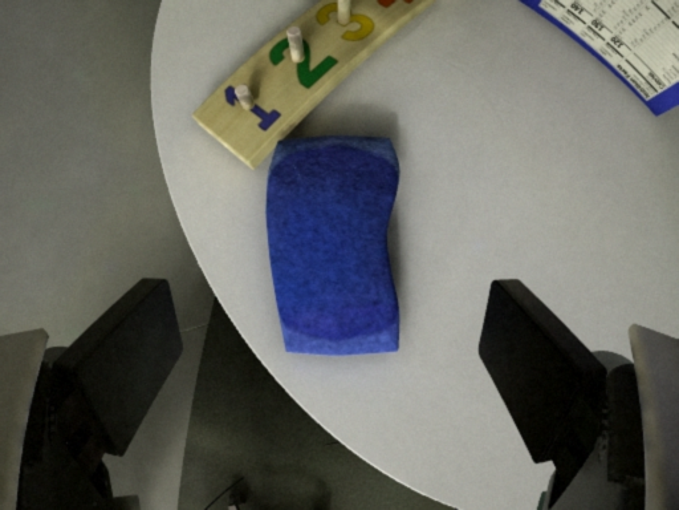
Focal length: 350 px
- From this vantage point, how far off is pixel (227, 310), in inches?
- Maybe 7.0 in.
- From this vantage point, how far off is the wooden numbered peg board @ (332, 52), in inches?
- Maybe 6.9 in.
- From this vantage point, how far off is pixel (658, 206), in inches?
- Maybe 7.3 in.
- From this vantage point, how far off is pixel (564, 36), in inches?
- Maybe 7.7 in.
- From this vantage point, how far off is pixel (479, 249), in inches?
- Maybe 7.2 in.
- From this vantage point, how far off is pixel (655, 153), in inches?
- Maybe 7.4 in.
